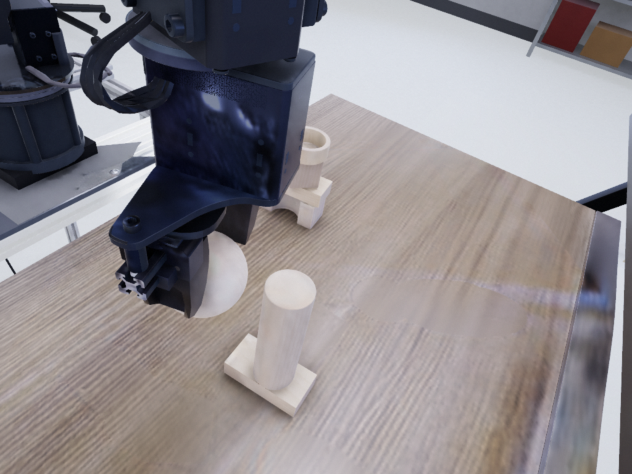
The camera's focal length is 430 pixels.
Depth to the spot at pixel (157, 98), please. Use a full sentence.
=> The camera's distance to the spot at pixel (157, 98) comes out to 4.9 inches.
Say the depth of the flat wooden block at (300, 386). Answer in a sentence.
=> Seen from the camera, the flat wooden block at (300, 386) lies at a depth of 11.9 inches.
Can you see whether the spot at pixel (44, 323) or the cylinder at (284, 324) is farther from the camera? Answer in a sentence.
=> Between the cylinder at (284, 324) and the spot at pixel (44, 323), the one that lies farther from the camera is the spot at pixel (44, 323).
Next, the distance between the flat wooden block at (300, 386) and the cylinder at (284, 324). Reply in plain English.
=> Straight-line distance, the flat wooden block at (300, 386) to the cylinder at (284, 324): 3.1 inches.
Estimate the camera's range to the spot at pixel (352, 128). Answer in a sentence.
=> The range from the camera to the spot at pixel (352, 128) is 24.2 inches.
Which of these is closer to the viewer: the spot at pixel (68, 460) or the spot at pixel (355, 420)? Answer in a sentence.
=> Of the spot at pixel (68, 460) and the spot at pixel (355, 420), the camera is closer to the spot at pixel (68, 460).
